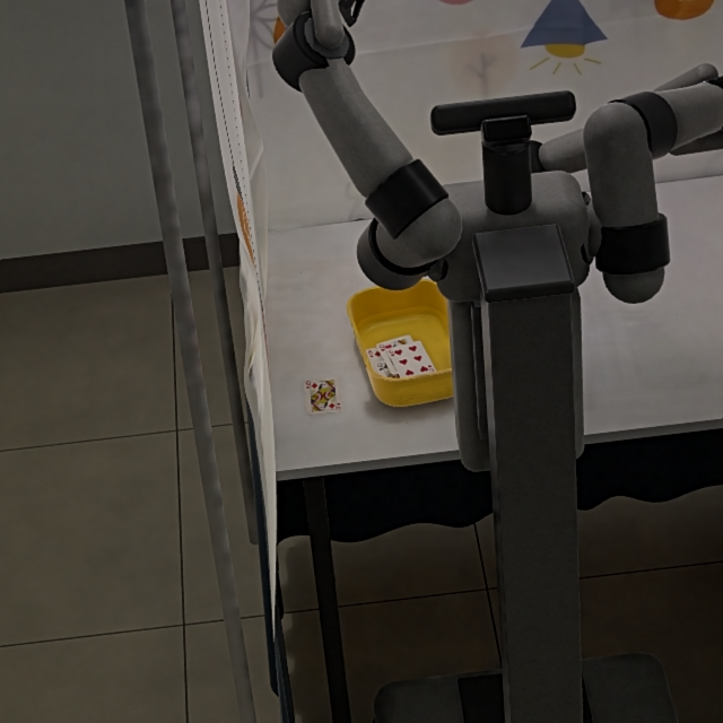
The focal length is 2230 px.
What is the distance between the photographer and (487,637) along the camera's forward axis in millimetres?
3931

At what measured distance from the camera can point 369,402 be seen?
3.298m

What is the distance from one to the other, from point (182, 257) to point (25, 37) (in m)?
2.047

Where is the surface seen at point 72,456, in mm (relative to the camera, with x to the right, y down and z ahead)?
(-570, 188, 4408)

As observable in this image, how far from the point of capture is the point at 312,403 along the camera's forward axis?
3.303 meters

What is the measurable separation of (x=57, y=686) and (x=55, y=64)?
4.369 ft

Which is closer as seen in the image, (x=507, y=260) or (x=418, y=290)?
(x=507, y=260)

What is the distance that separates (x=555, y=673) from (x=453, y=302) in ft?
1.864

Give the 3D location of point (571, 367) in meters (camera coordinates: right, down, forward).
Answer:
(0.259, 0.008, 2.761)

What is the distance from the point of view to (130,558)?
4.163 meters

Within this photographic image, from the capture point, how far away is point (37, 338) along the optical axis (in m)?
4.724

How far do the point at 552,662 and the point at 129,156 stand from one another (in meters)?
1.973

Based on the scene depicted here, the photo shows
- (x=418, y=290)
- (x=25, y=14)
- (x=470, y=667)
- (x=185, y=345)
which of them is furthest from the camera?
(x=25, y=14)

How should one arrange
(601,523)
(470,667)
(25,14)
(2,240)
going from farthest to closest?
(2,240), (25,14), (601,523), (470,667)

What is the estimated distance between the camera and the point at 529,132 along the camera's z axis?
2.727m

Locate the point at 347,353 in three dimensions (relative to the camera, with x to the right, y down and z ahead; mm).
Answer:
(-21, -13, 3396)

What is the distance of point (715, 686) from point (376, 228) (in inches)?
53.80

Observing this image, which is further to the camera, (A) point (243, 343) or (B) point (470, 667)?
(A) point (243, 343)

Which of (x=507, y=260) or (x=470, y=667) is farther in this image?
(x=470, y=667)

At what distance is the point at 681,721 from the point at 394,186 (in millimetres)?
1416

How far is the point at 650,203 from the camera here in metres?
2.812

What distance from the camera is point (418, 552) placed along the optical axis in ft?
13.501

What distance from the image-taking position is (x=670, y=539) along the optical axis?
4.092 m
